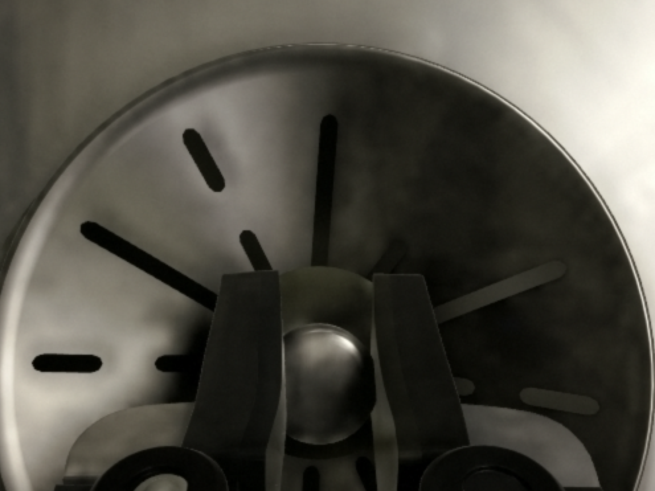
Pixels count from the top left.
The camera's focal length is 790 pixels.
Is it pixel 39,77 or pixel 289,424 that's farther from the camera? Tell me briefly. -> Given pixel 39,77 and pixel 289,424, the farther one from the lens is pixel 39,77.
Need the farther of pixel 650,7 and pixel 516,226 from the camera. Tell me briefly. -> Ranking pixel 650,7 and pixel 516,226 by depth, the farther comes out as pixel 650,7.
Is pixel 336,115 at less than 4 cm from the camera? (Y/N) -> N
What's the camera depth reading for pixel 401,23 (cm)? Tell me briefly. -> Looking through the camera, pixel 401,23 is about 14.0 cm away.
Next, the distance between pixel 516,226 and pixel 372,114. Measure in cm. Tell me briefly. -> As the crow flies, pixel 516,226 to pixel 372,114 is 2.5 cm.
